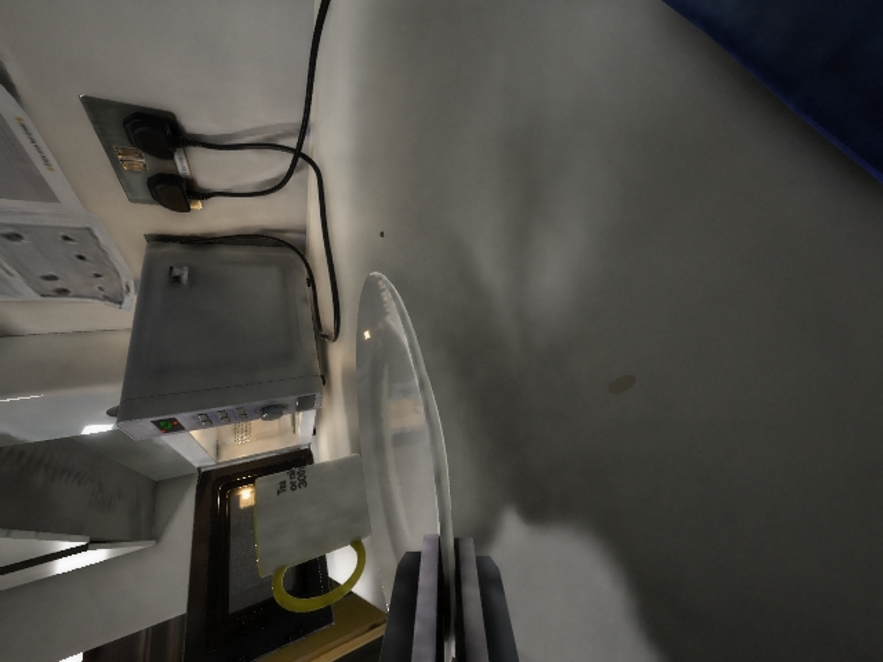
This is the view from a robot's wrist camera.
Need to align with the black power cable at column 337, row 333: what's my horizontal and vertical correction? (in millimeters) left 128 millimetres; up 35 millimetres
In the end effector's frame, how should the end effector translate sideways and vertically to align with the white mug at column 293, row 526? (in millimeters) left 128 millimetres; down 112 millimetres
